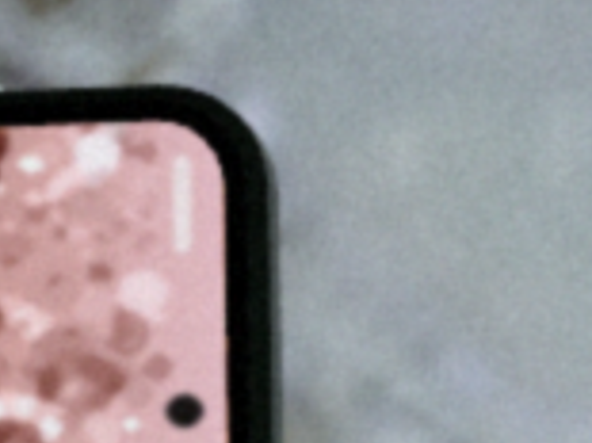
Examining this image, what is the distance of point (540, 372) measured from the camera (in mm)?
385

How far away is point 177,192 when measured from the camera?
7.38 inches

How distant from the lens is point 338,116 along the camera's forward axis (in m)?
0.34

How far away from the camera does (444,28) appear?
312mm

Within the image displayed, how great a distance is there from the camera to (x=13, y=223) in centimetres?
19.0

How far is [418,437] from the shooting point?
433 mm

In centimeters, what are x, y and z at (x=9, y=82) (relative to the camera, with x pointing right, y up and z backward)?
(-4.9, 2.4, -32.1)

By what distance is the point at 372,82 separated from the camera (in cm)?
33.1

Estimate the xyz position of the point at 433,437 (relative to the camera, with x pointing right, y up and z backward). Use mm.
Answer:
(32, -51, -432)

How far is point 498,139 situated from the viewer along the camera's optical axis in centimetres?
33.3

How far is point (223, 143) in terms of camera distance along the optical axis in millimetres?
188

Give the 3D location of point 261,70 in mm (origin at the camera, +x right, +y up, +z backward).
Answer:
(-6, 27, -336)
